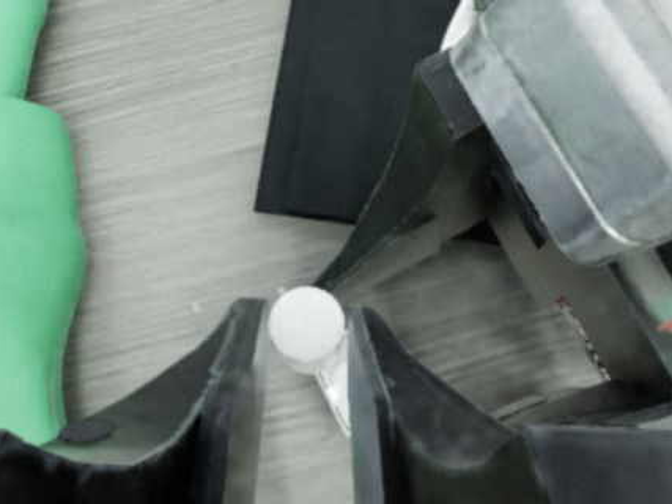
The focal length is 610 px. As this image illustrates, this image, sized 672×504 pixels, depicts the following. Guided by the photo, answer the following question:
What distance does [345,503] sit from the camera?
0.736ft

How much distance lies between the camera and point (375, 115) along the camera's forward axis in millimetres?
258

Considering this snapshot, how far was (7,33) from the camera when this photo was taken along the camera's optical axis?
0.798 ft

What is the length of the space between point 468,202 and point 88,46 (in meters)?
0.188

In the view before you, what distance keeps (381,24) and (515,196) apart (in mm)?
122

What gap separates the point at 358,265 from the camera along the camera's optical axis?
200 mm

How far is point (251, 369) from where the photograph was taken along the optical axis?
0.101 meters

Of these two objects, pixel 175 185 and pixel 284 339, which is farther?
pixel 175 185

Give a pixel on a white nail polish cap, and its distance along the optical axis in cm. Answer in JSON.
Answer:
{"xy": [317, 331], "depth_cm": 12.6}

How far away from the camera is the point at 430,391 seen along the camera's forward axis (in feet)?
0.301

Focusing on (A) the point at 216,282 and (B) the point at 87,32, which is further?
(B) the point at 87,32

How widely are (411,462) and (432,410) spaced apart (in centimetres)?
1.4

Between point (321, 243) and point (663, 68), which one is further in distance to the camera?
point (321, 243)

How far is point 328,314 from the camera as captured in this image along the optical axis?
0.127 metres

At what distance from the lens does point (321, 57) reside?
26.5 centimetres

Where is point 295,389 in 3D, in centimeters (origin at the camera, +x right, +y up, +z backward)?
(-1.6, -5.3, -23.5)

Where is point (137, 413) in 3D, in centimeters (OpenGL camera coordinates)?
(-2.5, -2.1, -7.8)

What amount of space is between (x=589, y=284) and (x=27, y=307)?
0.582 feet
